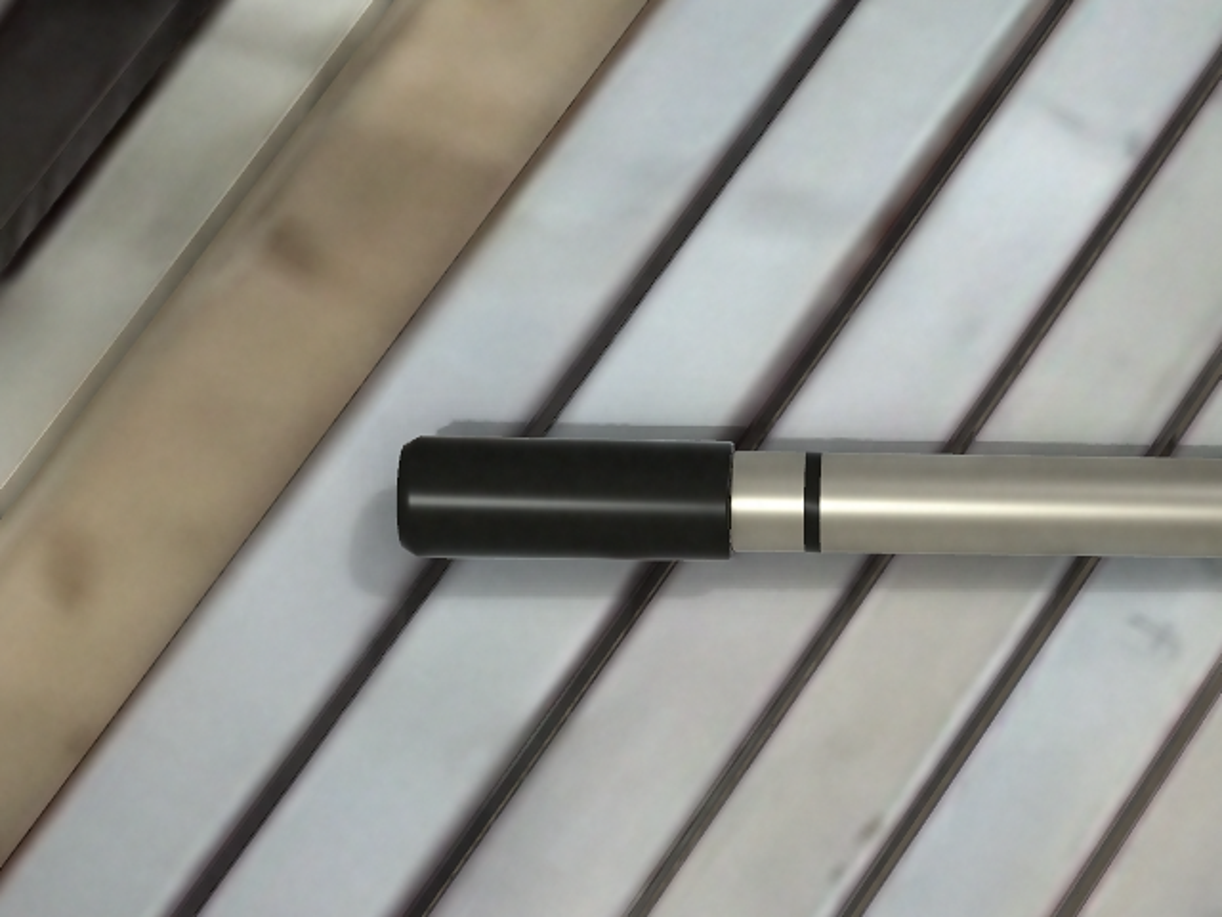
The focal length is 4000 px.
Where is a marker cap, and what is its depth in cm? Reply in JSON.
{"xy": [608, 520], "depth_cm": 48.9}
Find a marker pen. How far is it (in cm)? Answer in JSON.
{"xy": [793, 491], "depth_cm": 48.8}
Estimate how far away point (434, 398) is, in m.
0.512
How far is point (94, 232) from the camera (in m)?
0.526
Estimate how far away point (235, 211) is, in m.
0.532
